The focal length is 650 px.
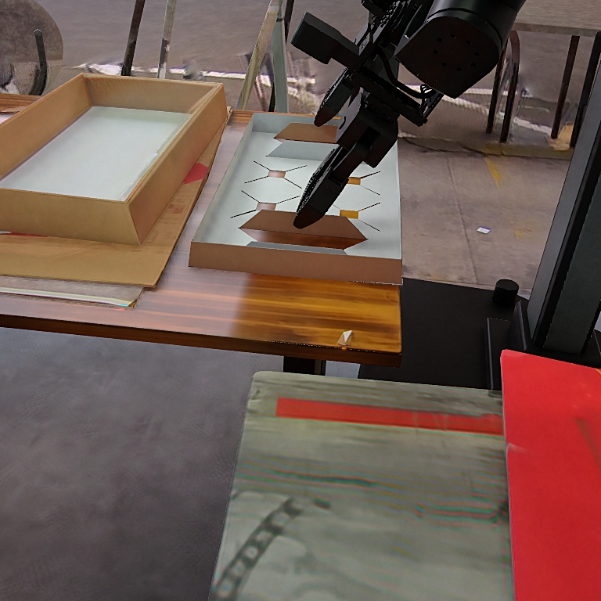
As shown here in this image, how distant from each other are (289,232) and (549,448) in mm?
427

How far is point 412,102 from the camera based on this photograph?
2.447 feet

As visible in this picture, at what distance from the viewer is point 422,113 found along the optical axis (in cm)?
73.4

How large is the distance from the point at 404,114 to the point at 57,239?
43.8 cm

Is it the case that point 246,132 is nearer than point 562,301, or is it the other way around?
point 246,132

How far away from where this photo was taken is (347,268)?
0.737 m

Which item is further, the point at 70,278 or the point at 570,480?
the point at 70,278

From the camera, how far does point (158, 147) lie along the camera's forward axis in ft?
3.395

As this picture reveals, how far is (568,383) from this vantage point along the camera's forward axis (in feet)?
2.013

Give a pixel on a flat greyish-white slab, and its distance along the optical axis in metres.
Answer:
(6, 285), 0.709 metres

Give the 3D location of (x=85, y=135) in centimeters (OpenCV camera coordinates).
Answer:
(-35.4, -27.1, 106.4)

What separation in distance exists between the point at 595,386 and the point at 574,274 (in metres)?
0.562

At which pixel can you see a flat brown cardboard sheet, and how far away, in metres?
(42, 261), 0.744 metres

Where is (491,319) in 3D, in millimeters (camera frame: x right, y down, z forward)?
(421, 42, 1427)

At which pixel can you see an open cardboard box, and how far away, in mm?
(90, 149), 1018 mm

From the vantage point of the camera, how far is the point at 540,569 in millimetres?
450

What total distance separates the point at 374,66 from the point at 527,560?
763 millimetres

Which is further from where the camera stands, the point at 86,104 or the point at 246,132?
the point at 86,104

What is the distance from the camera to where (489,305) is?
1.525 metres

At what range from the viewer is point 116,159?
0.989m
